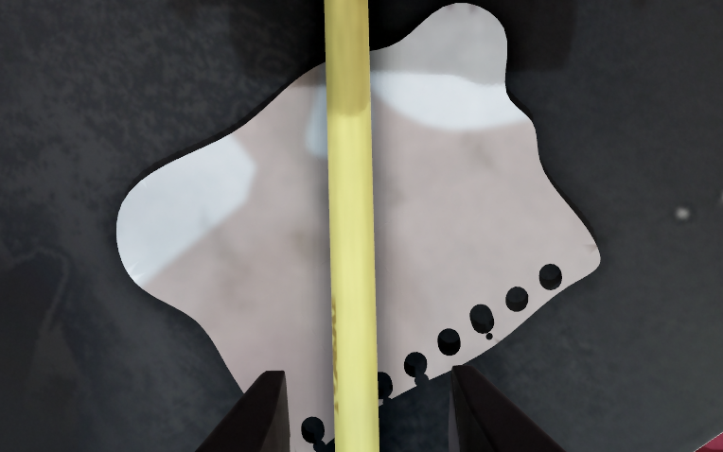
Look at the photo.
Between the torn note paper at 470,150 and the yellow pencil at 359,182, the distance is 27mm.
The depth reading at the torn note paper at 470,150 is 182mm.
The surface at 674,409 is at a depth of 184mm.
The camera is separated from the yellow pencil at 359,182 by 173mm.
